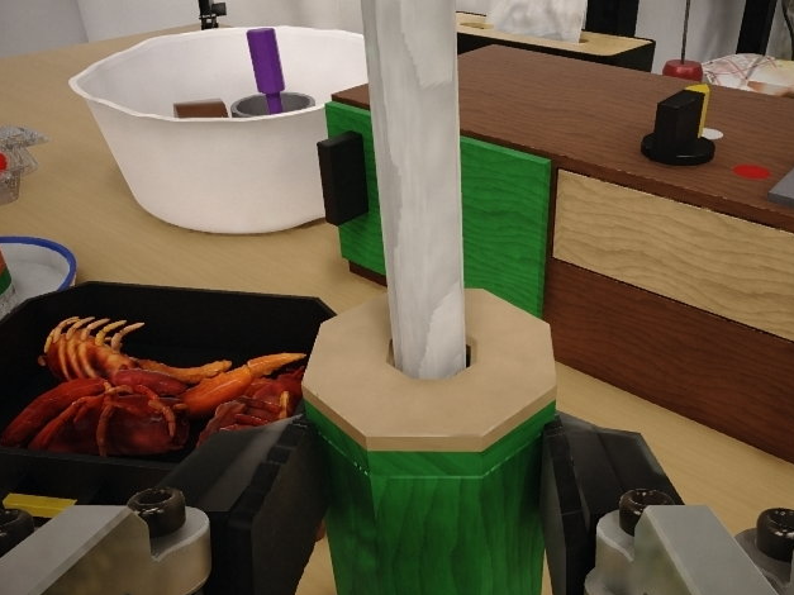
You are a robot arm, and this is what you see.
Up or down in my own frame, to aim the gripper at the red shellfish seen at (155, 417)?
Down

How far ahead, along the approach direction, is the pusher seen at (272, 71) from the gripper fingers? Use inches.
Approx. 14.5 in

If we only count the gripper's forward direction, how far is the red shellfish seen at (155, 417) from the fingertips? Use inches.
Approx. 5.8 in

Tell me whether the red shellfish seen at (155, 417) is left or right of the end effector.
Left

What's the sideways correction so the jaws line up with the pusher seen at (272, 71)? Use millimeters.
Left 133 mm

